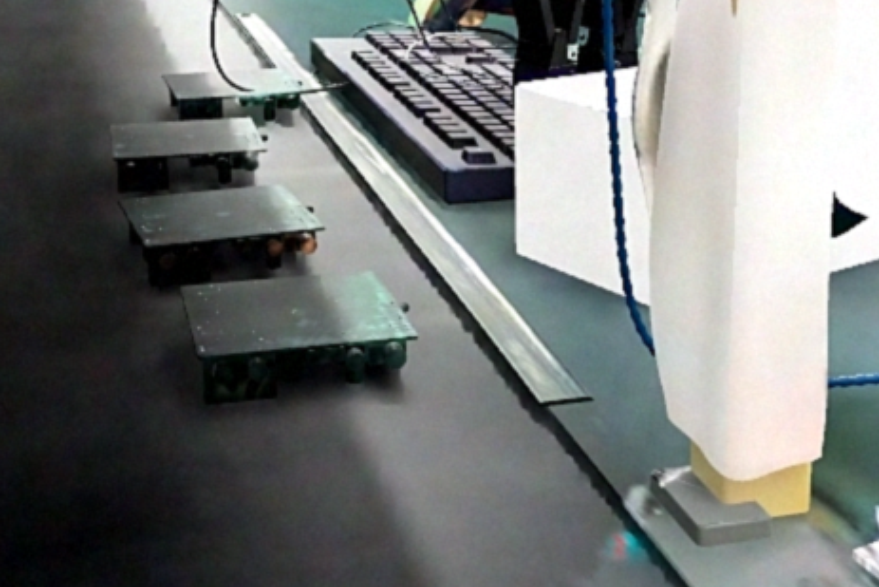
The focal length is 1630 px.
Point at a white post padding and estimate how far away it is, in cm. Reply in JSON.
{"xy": [745, 221], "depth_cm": 52.1}
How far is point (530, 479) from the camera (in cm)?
59.9
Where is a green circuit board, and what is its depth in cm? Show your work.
Location: (321, 321)
Edge pixels: (193, 345), (411, 322)
Apparent span = √((411 − 193)² + (345 − 322)²) = 219 px
Actual span ≈ 9.1 cm
Distance from the camera = focal length × actual span ÷ apparent span = 1630 × 9.1 ÷ 219 = 67.7 cm
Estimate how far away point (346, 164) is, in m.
1.049
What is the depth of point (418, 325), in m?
0.758
